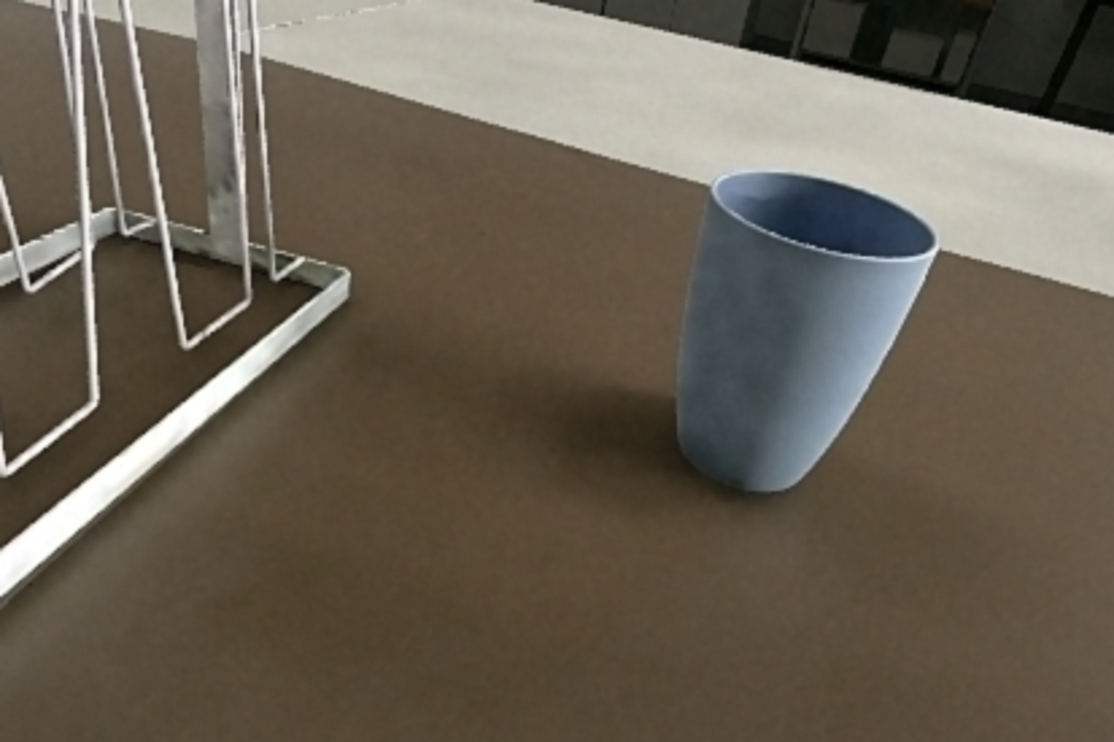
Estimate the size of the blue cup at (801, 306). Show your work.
True size ≈ 12.1 cm
Edges: (755, 490), (833, 181)
Apparent size = √((833 - 755)² + (490 - 181)²) = 319 px
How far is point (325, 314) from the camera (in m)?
0.379
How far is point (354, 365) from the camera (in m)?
0.356
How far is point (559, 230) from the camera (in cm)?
50.9
